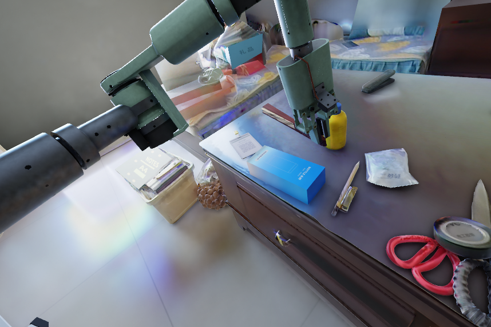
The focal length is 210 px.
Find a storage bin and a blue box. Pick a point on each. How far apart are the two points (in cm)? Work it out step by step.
Storage bin: pixel (165, 191), depth ~ 102.8 cm
Blue box: pixel (306, 187), depth ~ 44.1 cm
Gap across the image ~ 50.3 cm
Depth gap = 102.8 - 44.1 = 58.7 cm
Straight-line distance = sqrt(gap across the image**2 + depth gap**2) = sqrt(50.3**2 + 58.7**2) = 77.3 cm
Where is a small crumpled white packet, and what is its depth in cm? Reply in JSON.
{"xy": [379, 163], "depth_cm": 46.8}
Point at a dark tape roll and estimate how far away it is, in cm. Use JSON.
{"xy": [460, 229], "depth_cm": 32.7}
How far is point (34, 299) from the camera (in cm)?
101.7
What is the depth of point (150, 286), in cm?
92.2
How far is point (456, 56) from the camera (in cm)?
98.4
